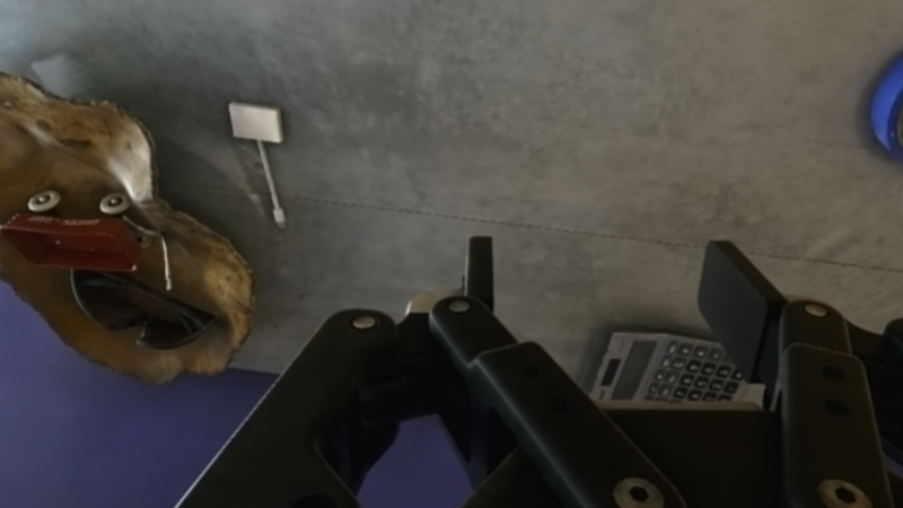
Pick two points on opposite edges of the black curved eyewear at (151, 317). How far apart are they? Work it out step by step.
True span ≈ 12.2 cm
Opposite edges: (71, 280), (196, 338)
Span in pixels = √((196 − 71)² + (338 − 280)²) = 138 px
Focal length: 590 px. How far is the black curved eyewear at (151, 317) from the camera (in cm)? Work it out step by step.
Distance from the camera = focal length × true span ÷ span in pixels = 590 × 12.2 ÷ 138 = 52.2 cm
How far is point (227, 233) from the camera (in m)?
0.522
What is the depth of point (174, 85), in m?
0.451
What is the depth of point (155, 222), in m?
0.489
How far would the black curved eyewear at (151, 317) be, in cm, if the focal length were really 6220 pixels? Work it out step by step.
Distance from the camera = focal length × true span ÷ span in pixels = 6220 × 12.2 ÷ 138 = 549.9 cm
